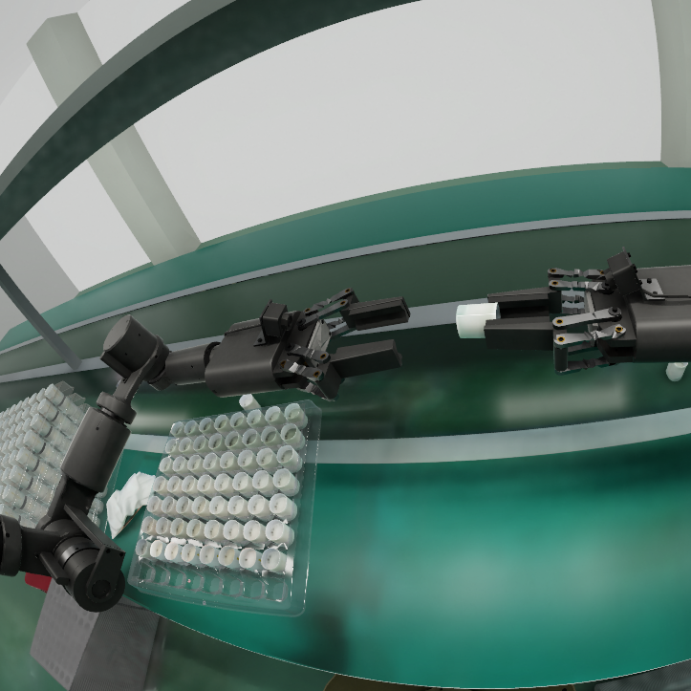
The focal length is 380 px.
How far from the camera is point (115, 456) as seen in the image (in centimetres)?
39.8

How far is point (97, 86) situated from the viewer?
23.4 cm

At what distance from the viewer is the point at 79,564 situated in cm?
26.9

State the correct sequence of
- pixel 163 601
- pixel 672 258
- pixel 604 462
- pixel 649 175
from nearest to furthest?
1. pixel 604 462
2. pixel 163 601
3. pixel 672 258
4. pixel 649 175

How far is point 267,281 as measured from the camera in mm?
1028

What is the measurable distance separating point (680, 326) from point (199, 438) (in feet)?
2.25

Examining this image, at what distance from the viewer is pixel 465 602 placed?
0.35 metres

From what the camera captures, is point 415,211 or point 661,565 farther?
point 415,211

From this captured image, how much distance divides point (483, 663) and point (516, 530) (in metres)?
0.17

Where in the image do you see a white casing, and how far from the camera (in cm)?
(474,319), 30.4 cm

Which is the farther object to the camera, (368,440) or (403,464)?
(368,440)

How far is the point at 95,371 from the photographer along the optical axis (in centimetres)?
105.7

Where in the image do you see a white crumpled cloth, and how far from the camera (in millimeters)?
[137, 484], 620 millimeters

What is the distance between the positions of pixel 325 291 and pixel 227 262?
1.683ft

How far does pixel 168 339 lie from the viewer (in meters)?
1.00

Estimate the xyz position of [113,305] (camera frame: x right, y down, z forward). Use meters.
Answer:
(-0.997, -0.174, 1.414)

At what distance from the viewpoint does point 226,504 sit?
51.6 centimetres

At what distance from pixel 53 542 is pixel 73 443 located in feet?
0.42

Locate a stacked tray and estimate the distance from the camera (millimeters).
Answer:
[45,439], 534 millimeters

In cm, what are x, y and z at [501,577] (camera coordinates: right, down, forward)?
(17.9, 26.9, 35.6)
